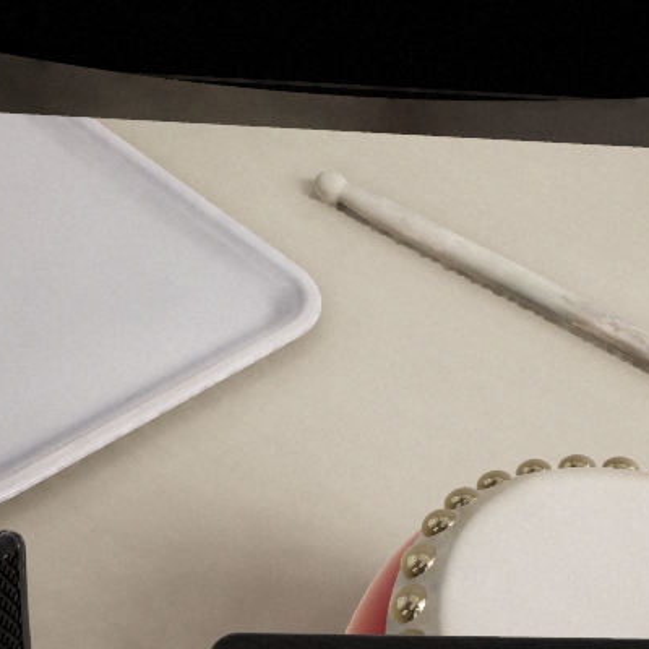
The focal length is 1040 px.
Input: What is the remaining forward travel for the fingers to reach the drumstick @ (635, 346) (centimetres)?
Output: The drumstick @ (635, 346): 32.6 centimeters.
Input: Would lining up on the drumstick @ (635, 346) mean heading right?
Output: Yes
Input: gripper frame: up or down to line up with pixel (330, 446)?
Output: To aim directly at pixel (330, 446), the end effector must shift, in its own frame, down.
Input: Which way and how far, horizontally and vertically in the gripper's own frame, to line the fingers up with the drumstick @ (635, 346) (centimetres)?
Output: The gripper should go 11.2 centimeters to the right and 3.7 centimeters down.
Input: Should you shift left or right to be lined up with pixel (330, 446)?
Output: For pixel (330, 446), it's left.
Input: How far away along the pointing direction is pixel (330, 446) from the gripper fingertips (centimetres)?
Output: Still 25.4 centimeters.
